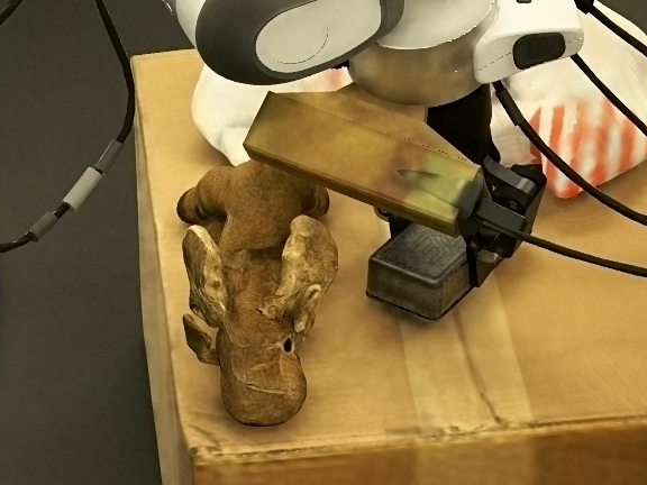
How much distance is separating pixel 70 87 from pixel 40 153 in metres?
0.121

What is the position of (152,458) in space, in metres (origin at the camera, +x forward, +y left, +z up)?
(1.637, 0.129, -0.163)

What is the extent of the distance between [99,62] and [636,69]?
77.7cm

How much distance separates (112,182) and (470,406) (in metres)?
0.746

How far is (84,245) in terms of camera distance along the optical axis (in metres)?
1.867

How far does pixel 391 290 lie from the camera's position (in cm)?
132.5

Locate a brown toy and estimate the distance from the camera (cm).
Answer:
(237, 285), 129.4 cm

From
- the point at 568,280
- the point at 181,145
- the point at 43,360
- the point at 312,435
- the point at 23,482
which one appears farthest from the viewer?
the point at 43,360

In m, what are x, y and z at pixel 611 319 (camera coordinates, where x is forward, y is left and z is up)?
(1.342, -0.177, -0.047)

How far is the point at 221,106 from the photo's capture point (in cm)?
147.6

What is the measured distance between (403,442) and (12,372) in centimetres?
55.3

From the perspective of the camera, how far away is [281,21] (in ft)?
3.580

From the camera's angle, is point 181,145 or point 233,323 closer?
point 233,323

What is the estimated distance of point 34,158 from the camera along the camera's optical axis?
1.978 metres

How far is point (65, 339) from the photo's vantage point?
69.13 inches

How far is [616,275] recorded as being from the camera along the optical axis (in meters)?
1.383

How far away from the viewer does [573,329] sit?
1332 mm

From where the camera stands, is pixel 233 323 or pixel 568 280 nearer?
pixel 233 323
